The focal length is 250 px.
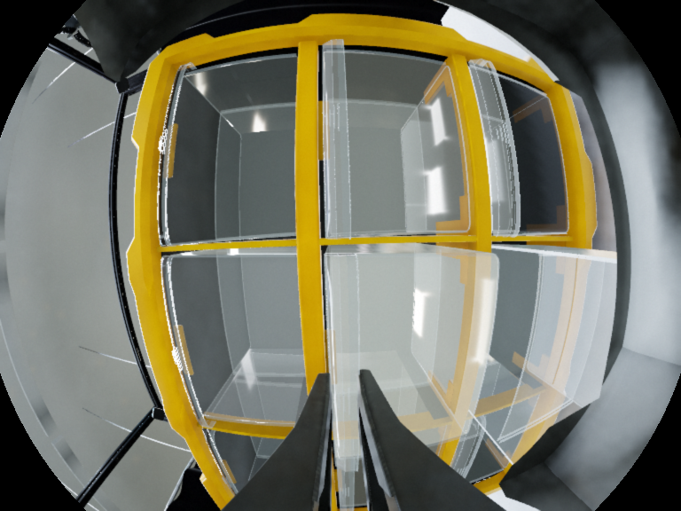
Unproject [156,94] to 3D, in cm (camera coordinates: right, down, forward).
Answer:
(-11.0, -9.6, 9.7)

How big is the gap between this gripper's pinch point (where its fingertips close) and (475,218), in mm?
104

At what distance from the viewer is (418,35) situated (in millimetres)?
100

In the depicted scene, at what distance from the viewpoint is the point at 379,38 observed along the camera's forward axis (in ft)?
0.343

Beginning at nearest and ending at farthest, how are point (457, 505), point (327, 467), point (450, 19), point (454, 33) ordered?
point (457, 505) → point (327, 467) → point (454, 33) → point (450, 19)

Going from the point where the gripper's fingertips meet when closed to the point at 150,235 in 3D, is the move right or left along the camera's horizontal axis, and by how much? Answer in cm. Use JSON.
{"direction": "left", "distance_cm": 10.6}

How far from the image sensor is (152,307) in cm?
11.0

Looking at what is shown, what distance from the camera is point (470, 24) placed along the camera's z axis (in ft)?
0.667

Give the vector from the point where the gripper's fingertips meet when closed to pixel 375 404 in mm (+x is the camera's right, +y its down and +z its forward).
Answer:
(10, -5, -26)

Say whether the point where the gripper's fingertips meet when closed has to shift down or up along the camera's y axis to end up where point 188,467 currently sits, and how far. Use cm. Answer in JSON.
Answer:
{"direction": "down", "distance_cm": 121.3}

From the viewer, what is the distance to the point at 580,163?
0.354 ft

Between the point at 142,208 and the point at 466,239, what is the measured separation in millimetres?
176

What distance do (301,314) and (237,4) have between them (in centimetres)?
136.3

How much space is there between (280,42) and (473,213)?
14.9 centimetres

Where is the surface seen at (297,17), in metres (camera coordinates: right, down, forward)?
(-0.208, -1.152, 0.794)

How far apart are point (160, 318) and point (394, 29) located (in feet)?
0.699

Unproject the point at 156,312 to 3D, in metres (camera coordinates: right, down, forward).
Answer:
(-0.105, 0.033, 0.112)

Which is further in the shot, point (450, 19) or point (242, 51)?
point (450, 19)

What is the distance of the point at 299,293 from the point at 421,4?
139.0 centimetres

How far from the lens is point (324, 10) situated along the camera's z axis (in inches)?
30.60

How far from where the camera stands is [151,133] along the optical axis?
0.330 ft

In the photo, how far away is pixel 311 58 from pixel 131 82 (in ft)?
4.992

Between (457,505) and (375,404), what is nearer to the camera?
(457,505)

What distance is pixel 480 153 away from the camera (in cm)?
11.5

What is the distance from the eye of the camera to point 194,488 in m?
0.759

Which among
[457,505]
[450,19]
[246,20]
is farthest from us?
[246,20]
